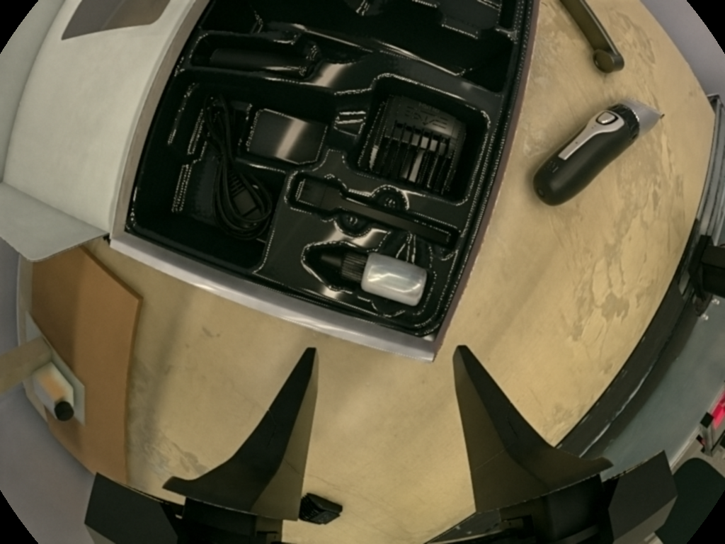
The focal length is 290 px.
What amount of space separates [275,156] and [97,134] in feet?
0.425

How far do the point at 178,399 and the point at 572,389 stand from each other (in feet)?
1.284

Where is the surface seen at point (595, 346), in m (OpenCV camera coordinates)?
(0.226, 0.073, 0.214)

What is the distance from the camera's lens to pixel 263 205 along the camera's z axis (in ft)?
0.544

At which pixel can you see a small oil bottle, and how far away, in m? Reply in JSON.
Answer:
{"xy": [408, 284], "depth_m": 0.143}

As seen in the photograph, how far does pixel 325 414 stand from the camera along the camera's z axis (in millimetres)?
226

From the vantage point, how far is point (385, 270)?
14.2cm

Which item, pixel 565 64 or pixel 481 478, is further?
pixel 565 64

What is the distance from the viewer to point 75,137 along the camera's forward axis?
0.117m

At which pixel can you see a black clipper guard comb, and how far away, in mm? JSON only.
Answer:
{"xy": [327, 511], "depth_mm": 242}

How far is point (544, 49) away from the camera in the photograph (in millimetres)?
162

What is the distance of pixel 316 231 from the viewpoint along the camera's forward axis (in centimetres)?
14.1

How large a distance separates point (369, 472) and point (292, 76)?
327 mm

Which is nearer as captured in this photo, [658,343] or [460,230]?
[460,230]

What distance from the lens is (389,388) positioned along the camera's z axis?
0.220 m

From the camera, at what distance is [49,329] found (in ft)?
0.686

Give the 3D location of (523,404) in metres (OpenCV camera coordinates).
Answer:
(0.151, 0.125, 0.225)

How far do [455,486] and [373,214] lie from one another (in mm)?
300

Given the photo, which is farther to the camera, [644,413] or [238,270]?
[644,413]

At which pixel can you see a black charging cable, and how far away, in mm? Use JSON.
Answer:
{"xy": [245, 213], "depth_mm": 169}

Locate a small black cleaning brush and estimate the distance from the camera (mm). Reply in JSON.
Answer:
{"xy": [335, 196], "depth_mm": 145}
